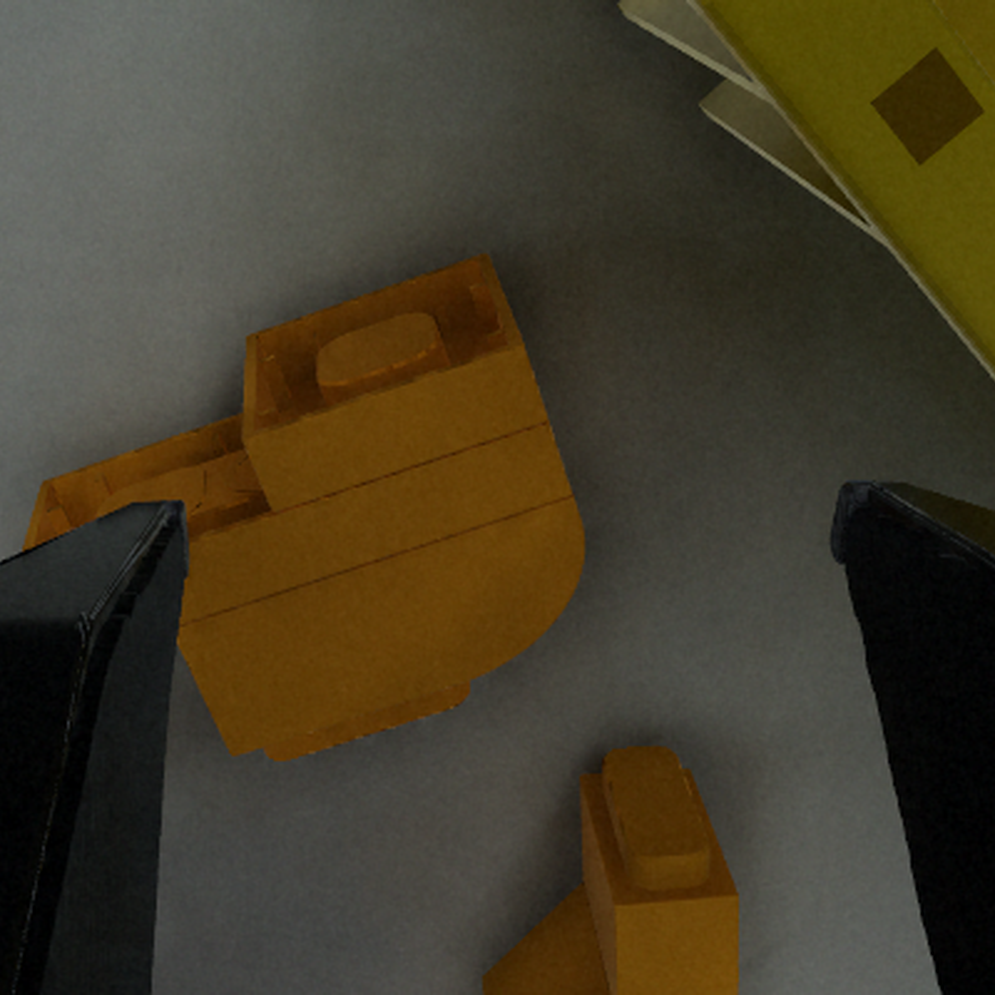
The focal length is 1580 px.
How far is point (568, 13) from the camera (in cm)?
18.2
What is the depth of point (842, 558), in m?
0.106
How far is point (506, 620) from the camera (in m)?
0.176
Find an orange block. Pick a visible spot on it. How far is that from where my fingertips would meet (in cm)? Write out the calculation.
Where the fingertips would meet: pixel (518, 520), depth ≈ 10.6 cm
Orange block: pixel (339, 585), depth ≈ 17.3 cm
Forward = object depth − fingertip depth = 17.3 − 10.6 = 6.7 cm
Right of the fingertips ≈ -1.3 cm
Down from the fingertips ≈ 0.8 cm
Distance = √(forward² + right² + down²) = √(6.7² + (-1.3)² + 0.8²) = 6.9 cm
